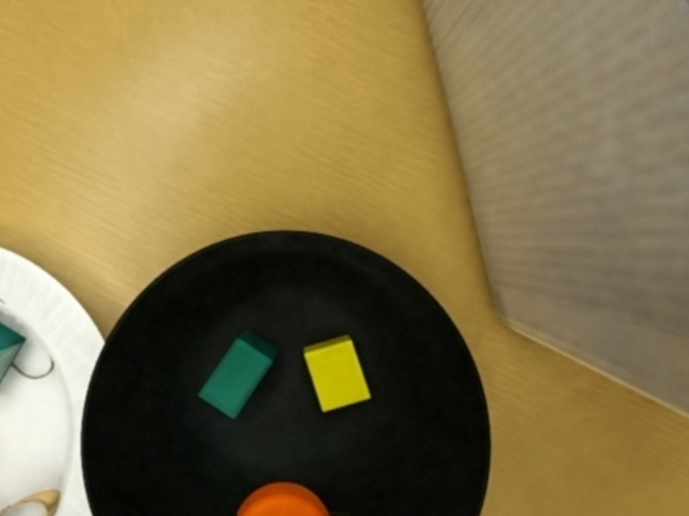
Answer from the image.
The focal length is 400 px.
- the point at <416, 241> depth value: 0.253 metres
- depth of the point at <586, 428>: 0.277 metres
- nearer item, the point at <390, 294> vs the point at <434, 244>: the point at <390, 294>
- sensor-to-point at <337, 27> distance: 0.236 metres
